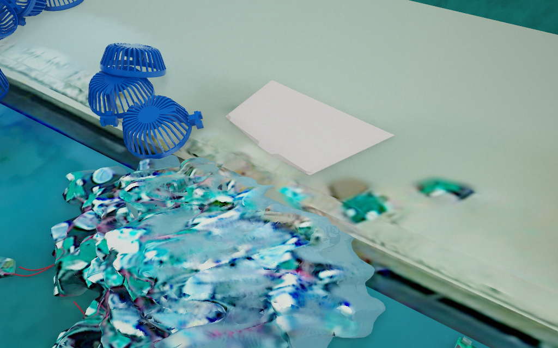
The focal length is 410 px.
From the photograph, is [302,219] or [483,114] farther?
[483,114]

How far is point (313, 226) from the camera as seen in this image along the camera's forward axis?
406 millimetres

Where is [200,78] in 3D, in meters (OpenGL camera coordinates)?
(-0.112, 0.138, -0.582)

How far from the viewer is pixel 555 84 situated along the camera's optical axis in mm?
561

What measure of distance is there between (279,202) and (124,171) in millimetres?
197

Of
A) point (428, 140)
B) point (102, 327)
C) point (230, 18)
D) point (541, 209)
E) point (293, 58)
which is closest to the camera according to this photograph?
point (102, 327)

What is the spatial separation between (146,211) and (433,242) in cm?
28.3

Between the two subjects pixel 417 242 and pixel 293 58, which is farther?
pixel 293 58

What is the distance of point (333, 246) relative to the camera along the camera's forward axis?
42.2 cm

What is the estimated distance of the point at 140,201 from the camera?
1.287 ft

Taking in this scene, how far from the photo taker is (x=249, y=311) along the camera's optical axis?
1.170 feet

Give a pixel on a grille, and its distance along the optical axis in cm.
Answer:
[132, 122], 48.1 cm

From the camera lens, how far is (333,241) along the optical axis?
1.356 ft

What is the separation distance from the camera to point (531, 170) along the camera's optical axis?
45.7 cm

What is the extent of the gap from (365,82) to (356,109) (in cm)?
6.2

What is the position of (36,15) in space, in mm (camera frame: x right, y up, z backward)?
(-423, 277, -710)

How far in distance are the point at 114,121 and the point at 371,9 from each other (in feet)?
1.558

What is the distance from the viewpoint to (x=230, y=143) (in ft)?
1.616

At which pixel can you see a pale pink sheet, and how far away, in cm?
[299, 123], 50.5 cm
